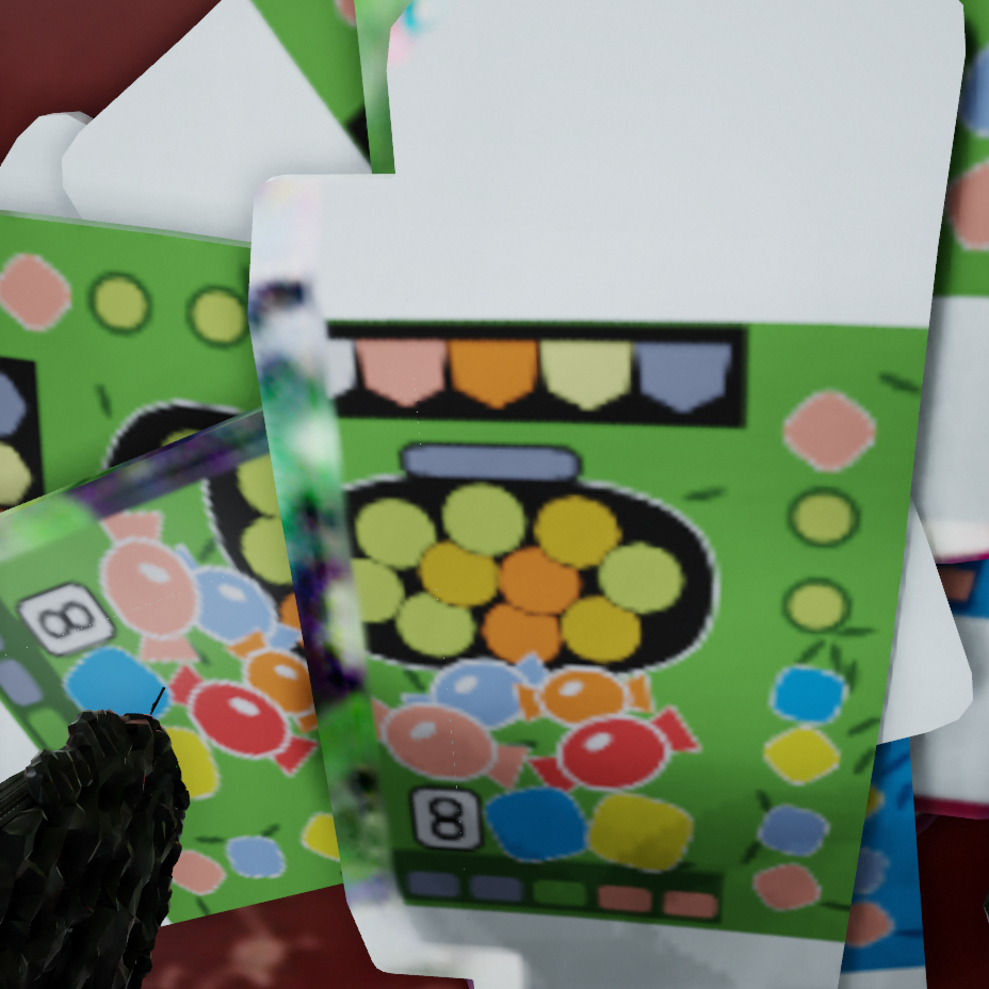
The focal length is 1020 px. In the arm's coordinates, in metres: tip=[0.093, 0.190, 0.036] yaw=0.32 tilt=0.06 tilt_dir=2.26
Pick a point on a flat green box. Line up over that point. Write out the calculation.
Flat green box: pixel (632, 280)
Spot straight below the gripper: (578, 690)
Offset right in the picture ≈ 0.003 m
Offset up in the picture ≈ 0.045 m
Picture right, in the arm's axes = (cos(yaw), sin(yaw)) = (cos(0.32), sin(0.32)) = (0.949, 0.315)
Picture up, in the arm's axes = (-sin(yaw), cos(yaw)) = (-0.315, 0.949)
Move = offset right * picture right + offset up * picture up = 0.003 * (0.949, 0.315) + 0.045 * (-0.315, 0.949) = (-0.011, 0.044) m
Target = tip + move = (0.093, 0.190) + (-0.011, 0.044) = (0.082, 0.234) m
Distance to move = sqrt((-0.011)^2 + 0.044^2) = 0.045 m
Lined up already (within 0.02 m)? 0.045 >= 0.02, so no
